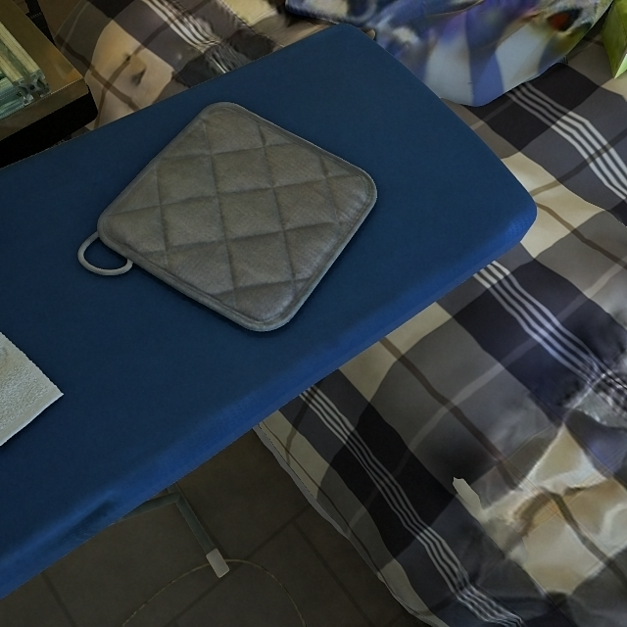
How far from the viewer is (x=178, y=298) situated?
519 millimetres

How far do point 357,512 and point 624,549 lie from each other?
1.138ft

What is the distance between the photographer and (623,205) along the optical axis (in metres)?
0.837

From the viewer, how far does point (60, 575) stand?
4.019 ft

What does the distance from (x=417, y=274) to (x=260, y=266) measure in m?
0.149

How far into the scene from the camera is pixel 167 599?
4.012 feet

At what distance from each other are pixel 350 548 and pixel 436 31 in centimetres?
104.2

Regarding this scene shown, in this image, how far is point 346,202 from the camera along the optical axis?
55.9 cm

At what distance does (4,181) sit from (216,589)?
990 millimetres

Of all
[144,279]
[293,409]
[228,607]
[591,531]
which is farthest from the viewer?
[228,607]

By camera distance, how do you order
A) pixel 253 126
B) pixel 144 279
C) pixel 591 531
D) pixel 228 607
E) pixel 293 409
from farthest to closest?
pixel 228 607 → pixel 293 409 → pixel 591 531 → pixel 253 126 → pixel 144 279

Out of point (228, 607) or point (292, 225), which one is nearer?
point (292, 225)

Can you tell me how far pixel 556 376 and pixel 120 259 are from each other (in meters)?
0.513

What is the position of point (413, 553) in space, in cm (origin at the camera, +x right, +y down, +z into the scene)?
(13.4, 32.0, 77.2)

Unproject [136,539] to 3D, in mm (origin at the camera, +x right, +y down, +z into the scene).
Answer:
(-387, 494, 1264)

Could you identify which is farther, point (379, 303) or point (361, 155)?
point (361, 155)

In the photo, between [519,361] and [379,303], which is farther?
[519,361]

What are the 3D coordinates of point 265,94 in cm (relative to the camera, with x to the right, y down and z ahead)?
(-5.3, -24.0, 63.3)

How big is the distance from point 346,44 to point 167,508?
3.413ft

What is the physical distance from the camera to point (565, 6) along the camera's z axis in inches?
34.84

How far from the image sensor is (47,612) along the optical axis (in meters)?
1.196

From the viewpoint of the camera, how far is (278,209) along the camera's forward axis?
55.5 centimetres

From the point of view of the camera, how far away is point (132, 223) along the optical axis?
53.6 cm
